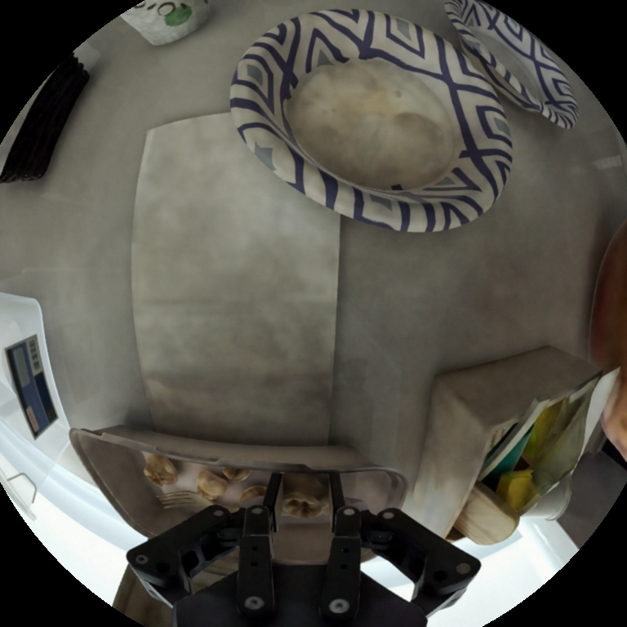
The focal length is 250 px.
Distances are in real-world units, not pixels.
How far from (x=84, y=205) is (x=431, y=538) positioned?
0.28m

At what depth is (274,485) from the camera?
4.63 inches

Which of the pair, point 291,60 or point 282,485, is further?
point 282,485

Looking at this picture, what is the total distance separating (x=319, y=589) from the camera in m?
0.05

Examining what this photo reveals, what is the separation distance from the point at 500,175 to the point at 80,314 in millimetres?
286

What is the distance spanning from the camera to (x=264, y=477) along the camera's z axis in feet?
0.50

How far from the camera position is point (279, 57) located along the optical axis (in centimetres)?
7.6

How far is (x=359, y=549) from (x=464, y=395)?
93 mm

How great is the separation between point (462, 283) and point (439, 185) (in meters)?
0.06

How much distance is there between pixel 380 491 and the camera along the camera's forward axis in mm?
123

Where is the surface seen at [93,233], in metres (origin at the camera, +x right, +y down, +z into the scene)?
(-0.156, -0.057, 0.118)

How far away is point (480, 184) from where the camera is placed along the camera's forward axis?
0.09 meters

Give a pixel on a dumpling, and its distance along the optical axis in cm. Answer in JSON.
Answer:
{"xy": [207, 486], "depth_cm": 13.7}

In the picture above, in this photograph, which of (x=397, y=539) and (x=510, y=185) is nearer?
(x=397, y=539)

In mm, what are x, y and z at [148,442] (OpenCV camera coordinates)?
(-108, 84, 119)

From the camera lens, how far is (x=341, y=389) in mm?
142

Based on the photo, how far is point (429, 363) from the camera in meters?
0.14

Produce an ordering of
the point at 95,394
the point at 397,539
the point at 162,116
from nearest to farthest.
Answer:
the point at 397,539 → the point at 162,116 → the point at 95,394

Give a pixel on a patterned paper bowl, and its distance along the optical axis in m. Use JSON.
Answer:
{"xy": [406, 122], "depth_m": 0.108}
